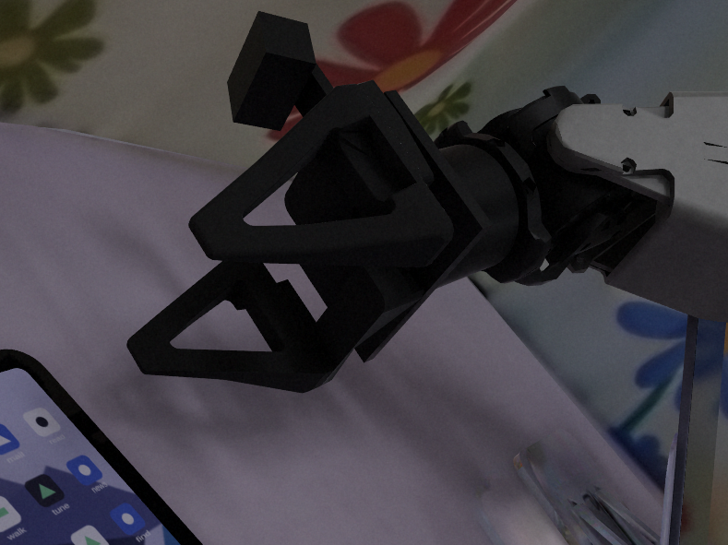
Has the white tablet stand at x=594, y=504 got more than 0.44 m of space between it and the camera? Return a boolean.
true
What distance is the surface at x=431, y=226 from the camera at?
0.29 m
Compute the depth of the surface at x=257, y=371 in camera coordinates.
0.35 m
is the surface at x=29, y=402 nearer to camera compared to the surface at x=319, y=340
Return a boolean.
true
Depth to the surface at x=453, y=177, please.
0.32 m
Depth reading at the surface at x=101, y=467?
0.31 m
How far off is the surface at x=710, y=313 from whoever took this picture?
0.45 m
